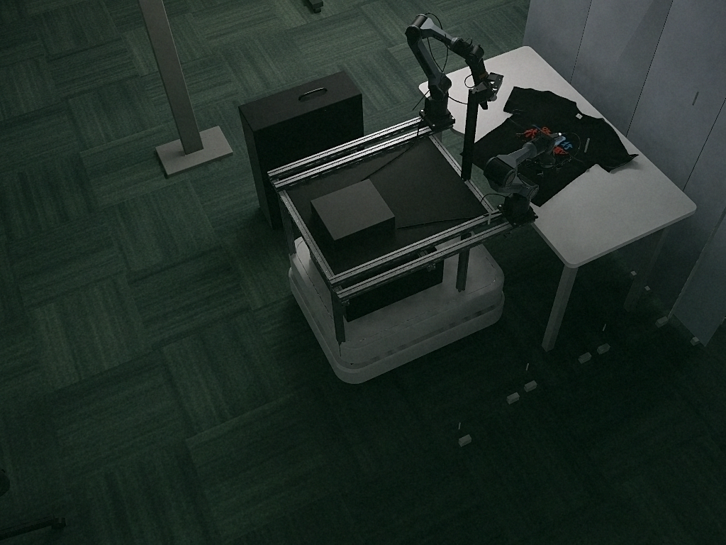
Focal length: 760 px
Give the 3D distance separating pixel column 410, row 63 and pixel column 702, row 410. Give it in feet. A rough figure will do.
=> 9
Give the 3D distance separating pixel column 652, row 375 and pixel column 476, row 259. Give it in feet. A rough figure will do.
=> 3
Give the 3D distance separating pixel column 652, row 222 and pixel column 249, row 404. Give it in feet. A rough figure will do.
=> 6
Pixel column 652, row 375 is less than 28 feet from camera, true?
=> yes
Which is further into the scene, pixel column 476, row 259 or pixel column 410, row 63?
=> pixel column 410, row 63
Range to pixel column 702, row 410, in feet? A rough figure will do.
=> 11
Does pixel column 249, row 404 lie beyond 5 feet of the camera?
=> yes
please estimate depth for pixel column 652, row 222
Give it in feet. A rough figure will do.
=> 10
